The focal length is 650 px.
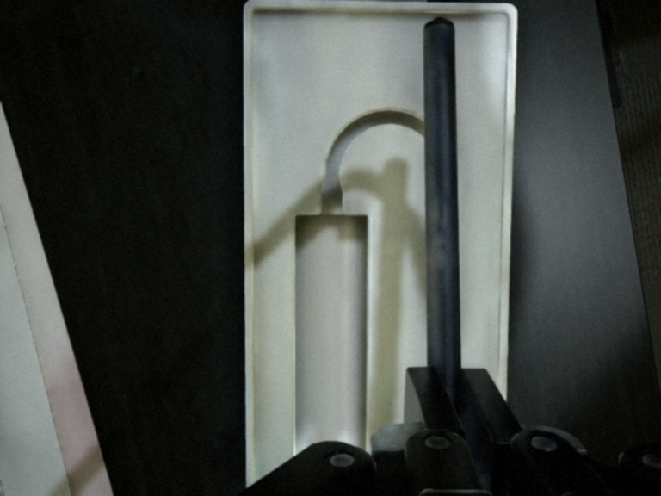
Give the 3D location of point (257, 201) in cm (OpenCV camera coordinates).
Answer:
(-2.5, -1.6, 22.8)

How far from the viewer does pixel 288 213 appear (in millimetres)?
228

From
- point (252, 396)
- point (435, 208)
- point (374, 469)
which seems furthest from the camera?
point (252, 396)

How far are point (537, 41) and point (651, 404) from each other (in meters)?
0.14

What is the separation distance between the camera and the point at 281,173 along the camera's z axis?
0.745 feet

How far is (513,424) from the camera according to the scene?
0.14 metres

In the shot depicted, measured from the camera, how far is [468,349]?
0.767ft

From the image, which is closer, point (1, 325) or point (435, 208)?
point (435, 208)

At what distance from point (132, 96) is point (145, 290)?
0.235 feet

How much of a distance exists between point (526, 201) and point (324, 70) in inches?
3.52

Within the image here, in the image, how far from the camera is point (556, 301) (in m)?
0.25

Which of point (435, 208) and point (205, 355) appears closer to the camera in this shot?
point (435, 208)

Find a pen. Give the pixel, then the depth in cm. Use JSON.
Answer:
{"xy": [445, 108], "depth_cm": 17.4}

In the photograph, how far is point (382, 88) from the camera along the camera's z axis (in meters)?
0.23

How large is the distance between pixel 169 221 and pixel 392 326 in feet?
0.30

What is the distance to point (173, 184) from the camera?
0.24 m

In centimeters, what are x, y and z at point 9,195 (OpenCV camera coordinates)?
(-11.8, -2.0, 24.1)

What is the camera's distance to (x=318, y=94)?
22.5 cm
